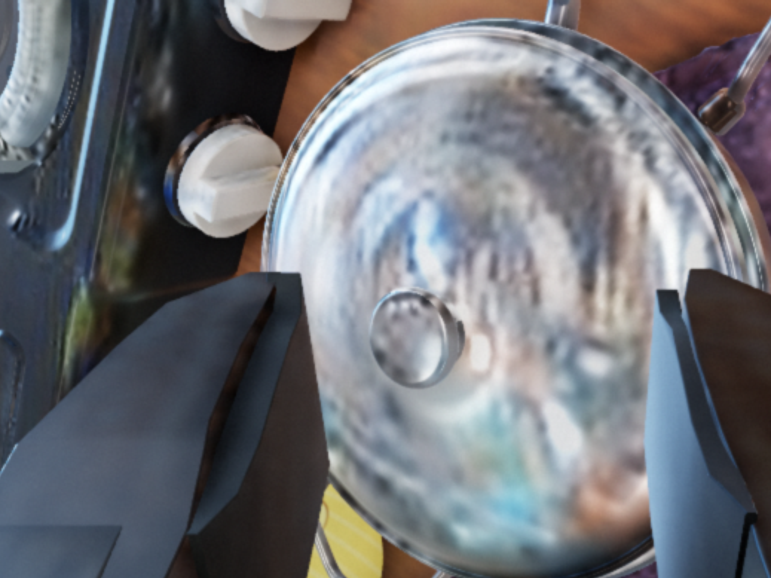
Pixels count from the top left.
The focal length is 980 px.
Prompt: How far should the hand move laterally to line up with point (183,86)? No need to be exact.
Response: 3 in left

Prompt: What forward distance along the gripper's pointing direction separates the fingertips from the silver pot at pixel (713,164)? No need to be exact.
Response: about 2 in

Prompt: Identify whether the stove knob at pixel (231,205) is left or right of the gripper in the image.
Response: left

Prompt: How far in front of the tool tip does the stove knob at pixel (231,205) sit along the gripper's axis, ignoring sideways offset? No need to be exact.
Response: about 5 in

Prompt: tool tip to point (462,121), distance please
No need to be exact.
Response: about 3 in

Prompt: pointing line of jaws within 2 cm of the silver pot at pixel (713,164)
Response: no

